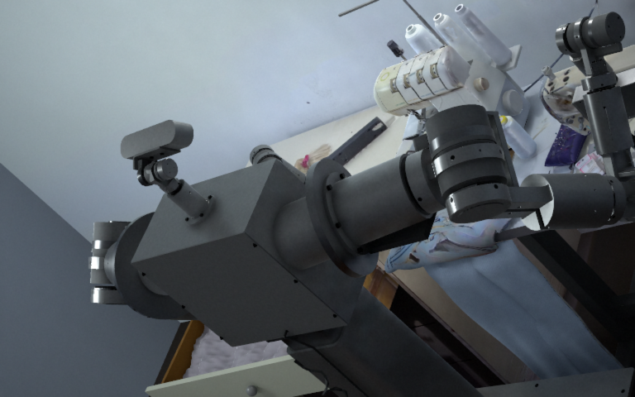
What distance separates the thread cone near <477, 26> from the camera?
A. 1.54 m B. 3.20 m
B
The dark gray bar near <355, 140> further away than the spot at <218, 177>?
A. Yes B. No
A
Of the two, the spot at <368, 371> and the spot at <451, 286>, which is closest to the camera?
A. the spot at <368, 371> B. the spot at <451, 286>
A
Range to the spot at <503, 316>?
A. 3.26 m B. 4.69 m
A
